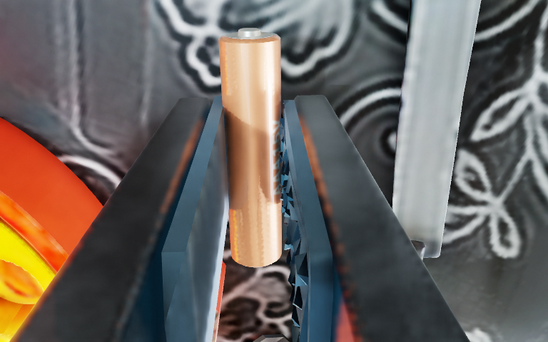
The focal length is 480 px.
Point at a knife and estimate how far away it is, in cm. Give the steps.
Pixel: (426, 112)
Edges: (397, 121), (458, 131)
Span in the image = sqrt((458 - 397)**2 + (131 - 121)**2) = 62 px
Actual span ~ 1.5 cm
Depth = focal length * actual span / span in the image = 480 * 1.5 / 62 = 11.6 cm
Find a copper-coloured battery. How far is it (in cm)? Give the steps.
Pixel: (252, 214)
Edges: (248, 27), (256, 267)
Span in the image = sqrt((256 - 248)**2 + (267 - 27)**2) = 240 px
Actual span ~ 4.4 cm
Depth = focal length * actual span / span in the image = 480 * 4.4 / 240 = 8.8 cm
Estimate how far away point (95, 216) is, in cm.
12.5
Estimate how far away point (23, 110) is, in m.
0.119
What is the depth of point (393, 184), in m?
0.130
